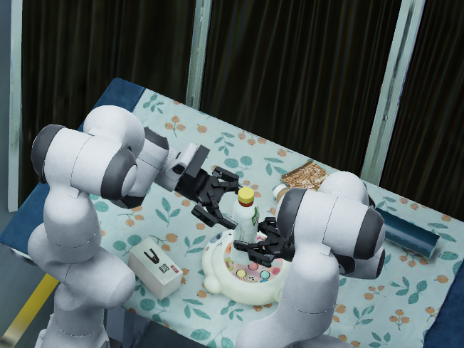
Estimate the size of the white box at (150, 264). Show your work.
Physical size ~ 13.9 cm
Edge pixels: (134, 247), (175, 290)
Size in pixels = sqrt((175 - 134)**2 + (290 - 247)**2) = 59 px
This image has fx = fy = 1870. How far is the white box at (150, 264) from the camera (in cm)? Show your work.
Distance from the camera = focal length * physical size / size in pixels = 1870 * 13.9 / 59 = 440.6 cm
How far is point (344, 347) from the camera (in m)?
3.826
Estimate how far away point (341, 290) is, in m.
4.400
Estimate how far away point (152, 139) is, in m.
4.062
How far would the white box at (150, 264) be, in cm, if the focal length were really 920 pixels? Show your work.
Distance from the camera = focal length * physical size / size in pixels = 920 * 13.9 / 59 = 216.7 cm
